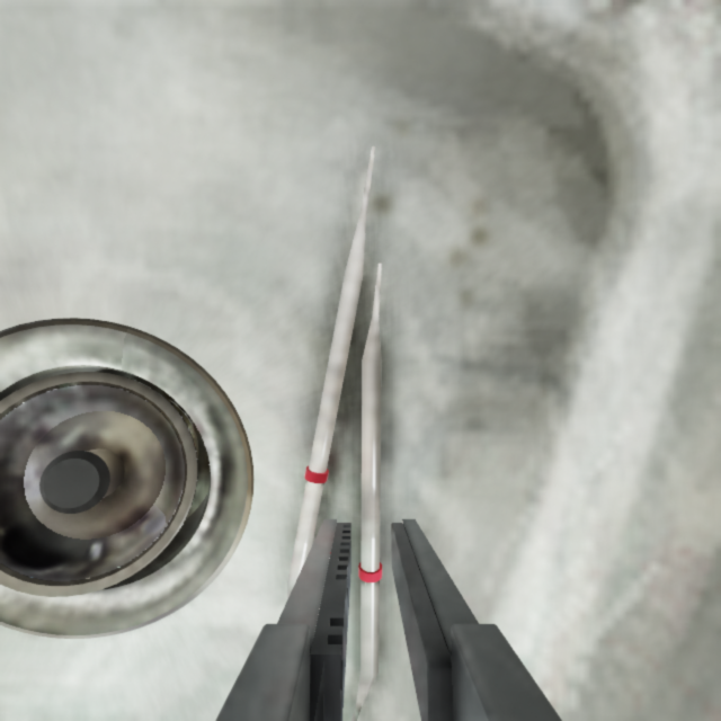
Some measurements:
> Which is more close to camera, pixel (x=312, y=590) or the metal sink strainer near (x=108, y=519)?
Pretty sure it's pixel (x=312, y=590).
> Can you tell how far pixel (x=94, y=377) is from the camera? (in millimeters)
Roughly 114 mm from the viewpoint.
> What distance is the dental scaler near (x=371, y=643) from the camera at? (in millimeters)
Depth: 112 mm.
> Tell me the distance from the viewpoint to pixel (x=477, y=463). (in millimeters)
117 mm, roughly.
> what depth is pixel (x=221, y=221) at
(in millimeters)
106 mm from the camera.
